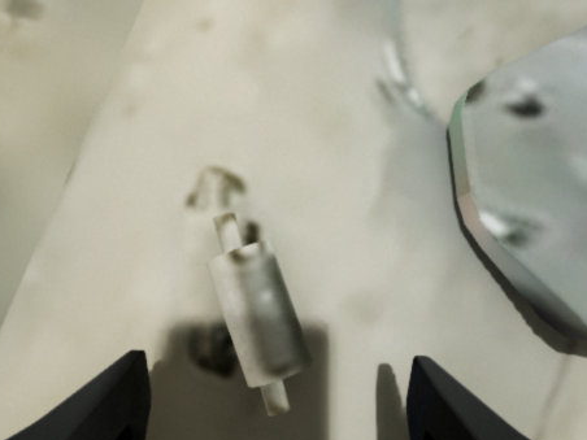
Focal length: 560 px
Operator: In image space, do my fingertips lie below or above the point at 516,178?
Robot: Below.
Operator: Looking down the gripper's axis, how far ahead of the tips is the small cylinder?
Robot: 2.0 cm.
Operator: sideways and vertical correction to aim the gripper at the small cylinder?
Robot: Left: 0.5 cm and up: 0.6 cm.
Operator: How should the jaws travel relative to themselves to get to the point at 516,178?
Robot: Right: 5.5 cm, up: 2.9 cm and forward: 3.6 cm.
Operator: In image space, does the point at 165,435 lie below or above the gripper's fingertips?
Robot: Below.
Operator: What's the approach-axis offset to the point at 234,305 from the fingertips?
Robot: 2.0 cm.
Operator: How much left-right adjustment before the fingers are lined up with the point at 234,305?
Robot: Left: 1.1 cm.
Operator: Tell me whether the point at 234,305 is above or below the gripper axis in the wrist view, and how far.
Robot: Up: 0.3 cm.
